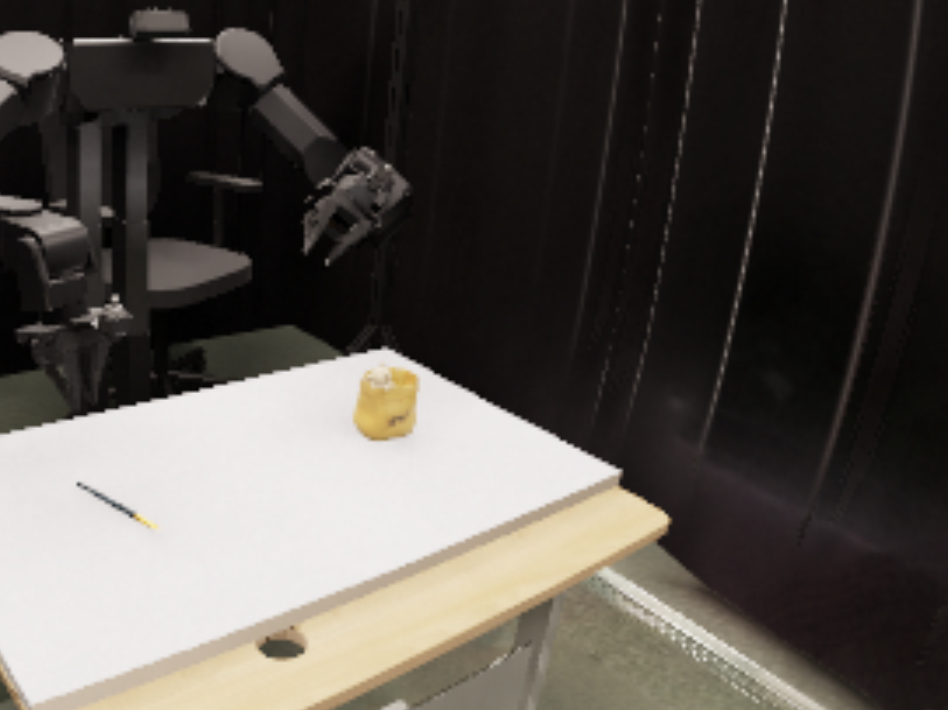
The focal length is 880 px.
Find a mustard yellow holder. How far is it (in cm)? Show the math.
Position in the image: (386, 407)
Edges: (382, 440), (389, 368)
Size in the image = √((389 − 382)² + (440 − 368)²) = 72 px
True size ≈ 9.8 cm
Depth = focal length × true size / size in the image = 880 × 9.8 / 72 = 119.8 cm
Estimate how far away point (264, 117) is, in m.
1.459
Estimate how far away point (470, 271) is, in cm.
270.6
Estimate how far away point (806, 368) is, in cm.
184.0
